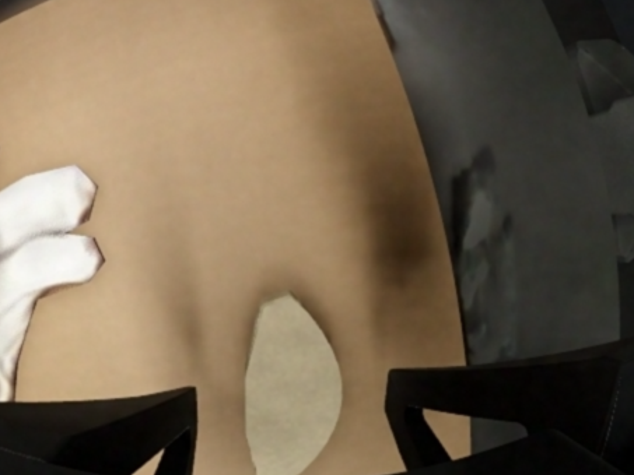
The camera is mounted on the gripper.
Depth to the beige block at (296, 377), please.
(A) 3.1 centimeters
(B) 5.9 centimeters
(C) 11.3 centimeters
C
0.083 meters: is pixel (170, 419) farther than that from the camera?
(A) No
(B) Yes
A
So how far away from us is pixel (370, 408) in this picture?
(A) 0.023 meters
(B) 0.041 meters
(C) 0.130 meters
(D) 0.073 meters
C
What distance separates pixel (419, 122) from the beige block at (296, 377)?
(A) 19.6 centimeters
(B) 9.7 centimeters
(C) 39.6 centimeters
B
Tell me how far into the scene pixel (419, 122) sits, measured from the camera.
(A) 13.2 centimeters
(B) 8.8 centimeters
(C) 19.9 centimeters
A
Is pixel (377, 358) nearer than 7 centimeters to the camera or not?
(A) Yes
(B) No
B
